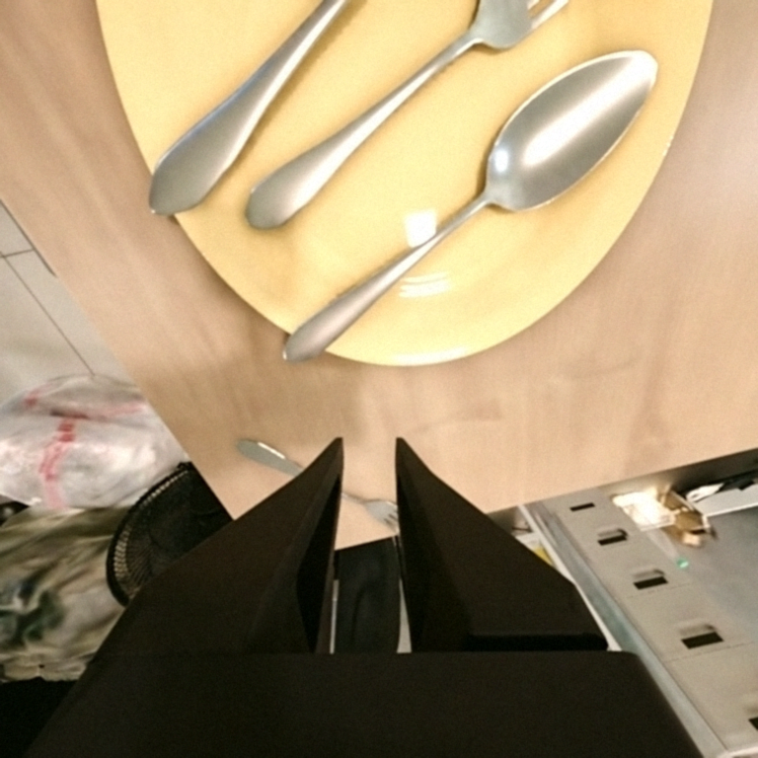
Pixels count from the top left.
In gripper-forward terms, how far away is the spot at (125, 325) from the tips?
6.2 cm
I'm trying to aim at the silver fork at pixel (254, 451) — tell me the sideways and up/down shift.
8.6 cm to the left, 5.7 cm down
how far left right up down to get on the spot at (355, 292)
0.7 cm to the left, 5.5 cm up
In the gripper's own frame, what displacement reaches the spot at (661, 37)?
11.8 cm to the right, 15.1 cm up, 6.9 cm forward
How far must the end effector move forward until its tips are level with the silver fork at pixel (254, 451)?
6.2 cm
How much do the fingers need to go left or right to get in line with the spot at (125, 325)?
13.7 cm to the left
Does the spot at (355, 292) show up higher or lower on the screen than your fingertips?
higher
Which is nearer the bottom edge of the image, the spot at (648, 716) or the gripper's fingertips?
the spot at (648, 716)
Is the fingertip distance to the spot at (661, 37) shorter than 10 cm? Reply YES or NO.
NO
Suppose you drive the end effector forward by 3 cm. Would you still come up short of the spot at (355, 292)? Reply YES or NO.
YES
